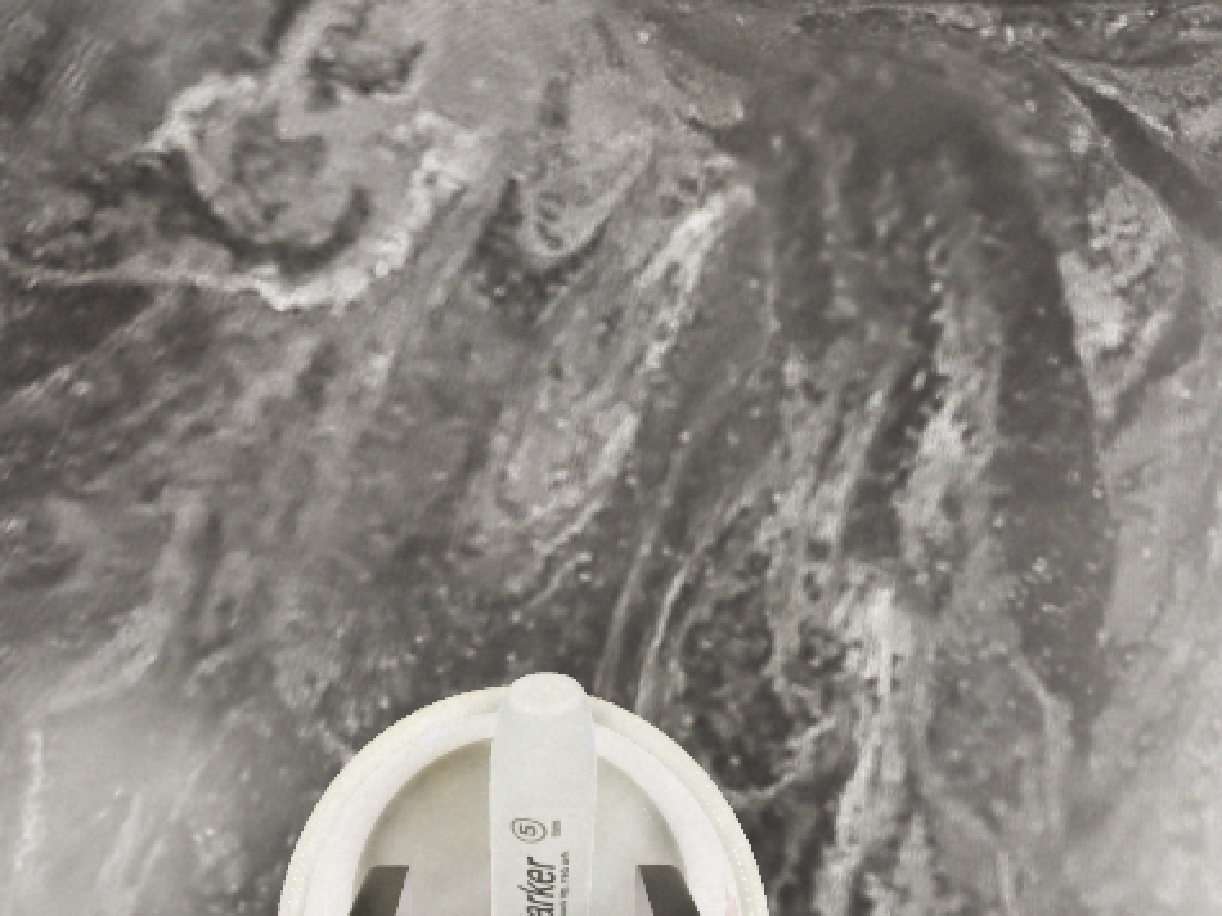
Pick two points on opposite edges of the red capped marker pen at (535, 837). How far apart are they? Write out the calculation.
Actual span ≈ 2.0 cm
Opposite edges: (492, 837), (594, 837)
Apparent span = 594 − 492 = 102 px
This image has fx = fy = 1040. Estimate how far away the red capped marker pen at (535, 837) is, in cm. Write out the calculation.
Depth = focal length × actual span ÷ apparent span = 1040 × 2.0 ÷ 102 = 20.4 cm
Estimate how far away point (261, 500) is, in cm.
32.2
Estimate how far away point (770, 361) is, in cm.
33.6
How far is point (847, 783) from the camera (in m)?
0.294
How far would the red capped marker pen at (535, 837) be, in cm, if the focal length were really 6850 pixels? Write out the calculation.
Depth = focal length × actual span ÷ apparent span = 6850 × 2.0 ÷ 102 = 134.3 cm
